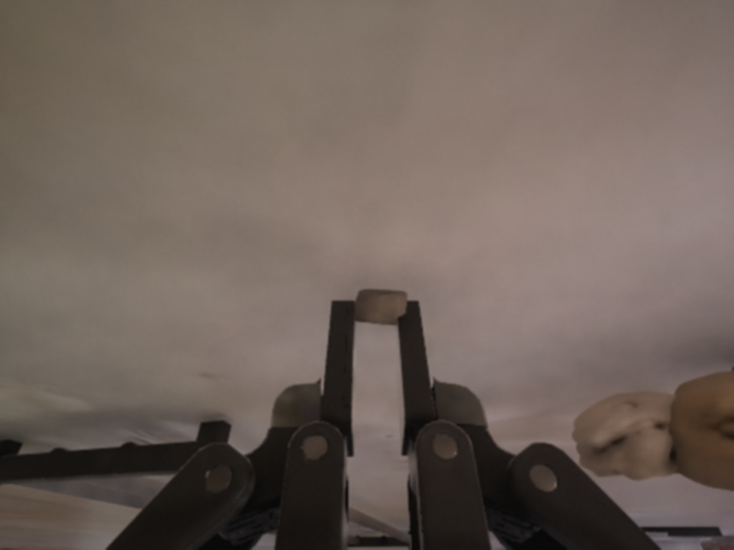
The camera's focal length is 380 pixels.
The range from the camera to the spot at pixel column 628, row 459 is 148 mm.
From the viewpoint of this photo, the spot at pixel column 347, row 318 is 106 mm away.
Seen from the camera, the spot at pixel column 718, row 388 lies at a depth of 150 mm.
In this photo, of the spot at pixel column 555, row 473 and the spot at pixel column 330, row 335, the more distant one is the spot at pixel column 330, row 335.
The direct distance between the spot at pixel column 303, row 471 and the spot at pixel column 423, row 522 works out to 24 mm.
